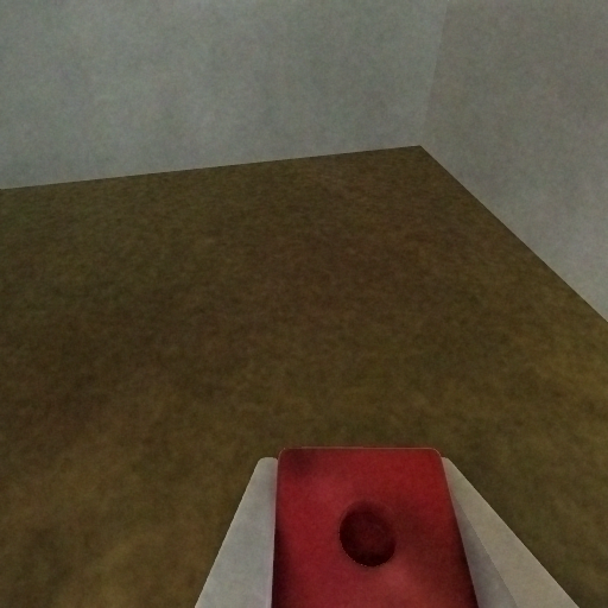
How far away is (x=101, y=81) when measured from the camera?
0.258 metres

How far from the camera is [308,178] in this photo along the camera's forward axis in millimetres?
298

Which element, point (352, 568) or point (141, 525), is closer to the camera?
point (352, 568)

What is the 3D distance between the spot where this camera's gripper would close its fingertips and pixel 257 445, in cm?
5.9

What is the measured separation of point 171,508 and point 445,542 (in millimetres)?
94

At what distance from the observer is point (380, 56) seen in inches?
11.30

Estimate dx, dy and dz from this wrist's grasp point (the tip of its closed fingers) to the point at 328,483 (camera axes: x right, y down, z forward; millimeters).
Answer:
(-7, -9, -18)

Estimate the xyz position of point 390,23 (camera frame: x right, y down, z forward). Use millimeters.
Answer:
(56, -182, 275)

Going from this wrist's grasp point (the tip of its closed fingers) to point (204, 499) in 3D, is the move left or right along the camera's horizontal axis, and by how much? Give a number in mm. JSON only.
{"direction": "left", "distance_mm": 44}

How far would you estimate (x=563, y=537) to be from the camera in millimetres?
130

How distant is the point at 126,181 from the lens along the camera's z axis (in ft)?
0.968

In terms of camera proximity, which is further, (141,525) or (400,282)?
(400,282)

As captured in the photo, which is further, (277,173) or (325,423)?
(277,173)

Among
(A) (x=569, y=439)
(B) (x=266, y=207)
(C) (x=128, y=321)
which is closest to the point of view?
(A) (x=569, y=439)

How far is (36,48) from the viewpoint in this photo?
24.0 centimetres

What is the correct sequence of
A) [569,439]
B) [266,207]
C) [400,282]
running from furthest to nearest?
[266,207] > [400,282] > [569,439]

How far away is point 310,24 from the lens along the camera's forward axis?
0.868 ft

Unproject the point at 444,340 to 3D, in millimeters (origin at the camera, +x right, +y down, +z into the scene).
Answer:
(63, 16, 189)

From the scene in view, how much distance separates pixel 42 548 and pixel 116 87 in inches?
9.85

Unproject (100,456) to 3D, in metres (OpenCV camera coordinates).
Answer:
(-0.072, 0.054, 0.149)

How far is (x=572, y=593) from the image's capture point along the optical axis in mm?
120

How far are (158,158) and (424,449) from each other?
10.95 inches

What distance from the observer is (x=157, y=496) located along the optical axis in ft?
0.456

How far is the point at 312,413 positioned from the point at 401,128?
252mm

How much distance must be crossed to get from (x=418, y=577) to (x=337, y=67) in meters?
0.297

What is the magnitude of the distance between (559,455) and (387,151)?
25.2cm

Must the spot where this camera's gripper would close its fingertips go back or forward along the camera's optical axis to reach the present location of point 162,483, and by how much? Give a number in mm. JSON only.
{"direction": "forward", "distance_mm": 42}
